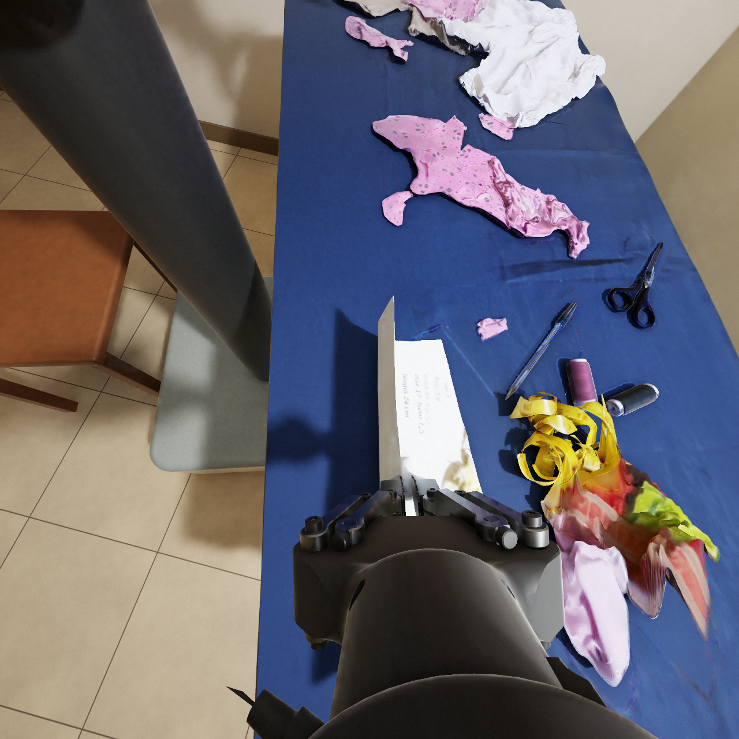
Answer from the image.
Report the depth value at the white crumpled cloth at (517, 67).
[1] 22 in
[2] 15 in
1
How far off is pixel (641, 104) from the pink spotted cloth at (444, 151)?
[1] 86 in
[2] 173 in
[3] 43 in
3
Tell me the distance between the camera and the beige cloth at (372, 6).
[1] 5 in
[2] 11 in
[3] 23 in
[4] 51 in
3
Which is the more faraway one, the pink spotted cloth at (444, 151) or the yellow measuring tape at (569, 414)?
[1] the pink spotted cloth
[2] the yellow measuring tape
1
For the log: distance between the beige cloth at (372, 6) and pixel (373, 588)?
[1] 53 in
[2] 35 in
2
depth of the pale pink crumpled cloth at (583, 626)
[1] 38 in
[2] 71 in
[3] 11 in
[4] 20 in
3
Quick one: pixel (140, 712) or pixel (118, 119), which is farther out from the camera?
[1] pixel (118, 119)
[2] pixel (140, 712)
2
